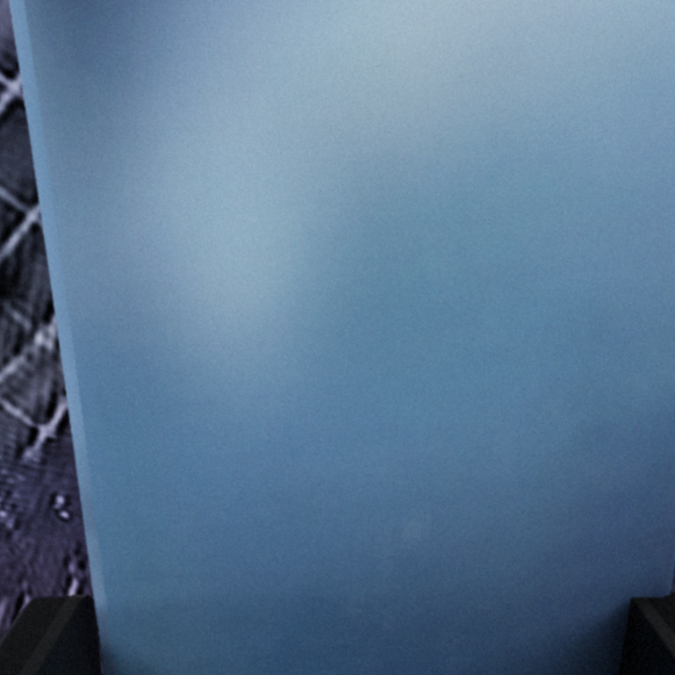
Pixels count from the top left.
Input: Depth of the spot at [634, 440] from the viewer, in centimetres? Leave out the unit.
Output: 6.9
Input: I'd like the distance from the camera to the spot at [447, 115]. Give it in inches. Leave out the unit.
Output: 2.3
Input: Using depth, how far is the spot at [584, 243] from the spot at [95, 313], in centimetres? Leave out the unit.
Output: 4.7
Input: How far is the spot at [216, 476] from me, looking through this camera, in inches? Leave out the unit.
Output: 2.7
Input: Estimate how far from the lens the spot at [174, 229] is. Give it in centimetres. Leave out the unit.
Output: 6.0
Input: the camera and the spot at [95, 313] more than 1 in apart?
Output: yes
